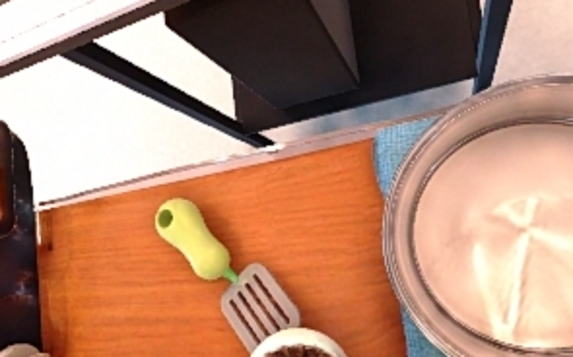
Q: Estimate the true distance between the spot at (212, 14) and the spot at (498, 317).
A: about 45.8 centimetres
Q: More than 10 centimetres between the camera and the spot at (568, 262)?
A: yes
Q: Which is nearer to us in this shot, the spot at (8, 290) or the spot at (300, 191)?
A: the spot at (300, 191)
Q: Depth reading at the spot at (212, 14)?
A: about 49.7 centimetres
